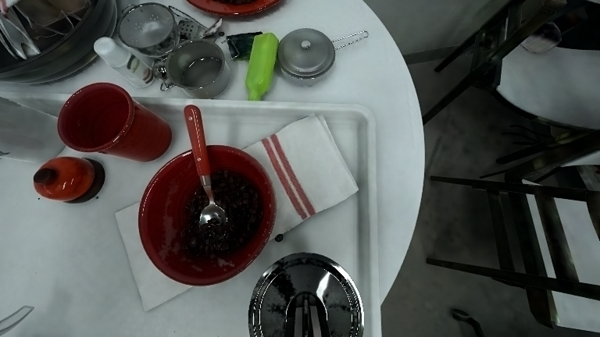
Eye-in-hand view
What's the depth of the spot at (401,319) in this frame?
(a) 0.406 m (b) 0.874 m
b
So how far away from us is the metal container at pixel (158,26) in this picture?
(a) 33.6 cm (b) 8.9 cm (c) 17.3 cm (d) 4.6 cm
a
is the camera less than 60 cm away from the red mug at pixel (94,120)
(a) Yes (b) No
a
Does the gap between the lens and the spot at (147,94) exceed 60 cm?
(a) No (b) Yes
a
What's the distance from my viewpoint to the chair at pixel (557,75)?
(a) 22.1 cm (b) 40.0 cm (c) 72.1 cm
c
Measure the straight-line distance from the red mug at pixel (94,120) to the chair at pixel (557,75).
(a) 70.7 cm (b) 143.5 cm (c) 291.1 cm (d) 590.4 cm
b
